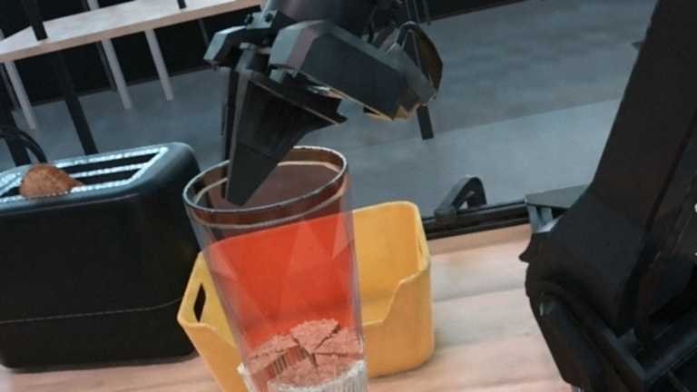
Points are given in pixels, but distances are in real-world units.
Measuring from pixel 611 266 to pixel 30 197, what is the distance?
1.652ft

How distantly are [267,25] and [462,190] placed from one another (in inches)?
16.65

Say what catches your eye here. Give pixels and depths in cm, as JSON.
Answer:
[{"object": "orange red cup", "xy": [269, 261], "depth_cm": 41.3}]

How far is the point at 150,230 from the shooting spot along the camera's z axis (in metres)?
0.678

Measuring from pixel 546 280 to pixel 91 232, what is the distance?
1.325 ft

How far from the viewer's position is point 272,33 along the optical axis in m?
0.460

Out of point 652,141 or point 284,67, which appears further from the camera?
point 284,67

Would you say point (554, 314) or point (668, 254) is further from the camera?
point (554, 314)

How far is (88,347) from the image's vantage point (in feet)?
2.402

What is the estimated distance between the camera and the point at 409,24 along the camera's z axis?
53.5cm

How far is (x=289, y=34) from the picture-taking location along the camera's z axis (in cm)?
39.8

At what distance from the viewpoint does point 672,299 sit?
46.2 cm

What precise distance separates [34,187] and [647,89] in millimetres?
541

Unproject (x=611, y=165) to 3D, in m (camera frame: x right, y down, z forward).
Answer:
(0.120, -0.014, 0.385)

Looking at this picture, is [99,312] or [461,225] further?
[461,225]

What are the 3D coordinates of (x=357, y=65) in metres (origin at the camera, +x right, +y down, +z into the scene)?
(0.004, -0.061, 0.393)

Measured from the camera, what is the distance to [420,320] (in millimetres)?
614

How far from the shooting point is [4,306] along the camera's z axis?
2.406 ft
